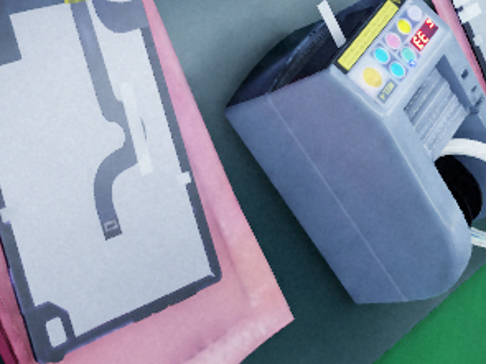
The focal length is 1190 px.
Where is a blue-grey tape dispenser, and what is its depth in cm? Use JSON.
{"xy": [351, 122], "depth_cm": 79.2}
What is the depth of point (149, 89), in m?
0.786
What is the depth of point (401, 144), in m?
0.781
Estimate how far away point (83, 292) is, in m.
0.724
